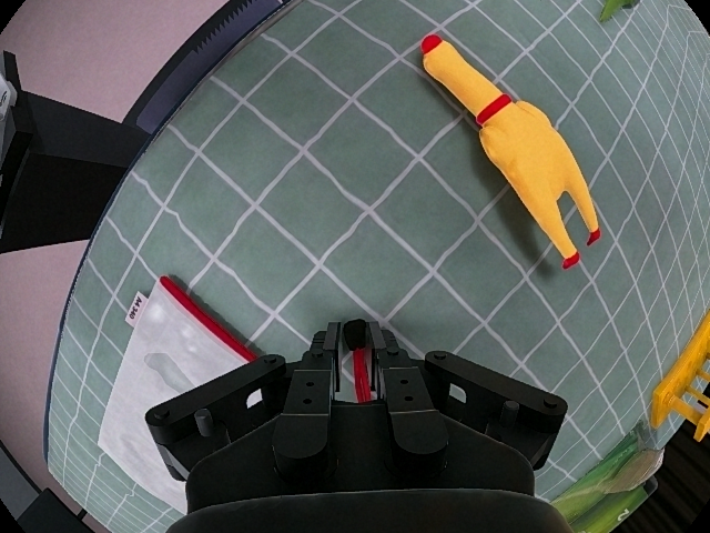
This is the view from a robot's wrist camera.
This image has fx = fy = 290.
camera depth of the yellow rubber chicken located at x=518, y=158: 12.2 centimetres
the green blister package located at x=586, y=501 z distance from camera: 17.1 centimetres
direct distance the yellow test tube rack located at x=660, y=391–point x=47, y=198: 71.9 centimetres
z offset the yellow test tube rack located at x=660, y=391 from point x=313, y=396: 9.7 centimetres
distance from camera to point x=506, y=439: 6.6 centimetres
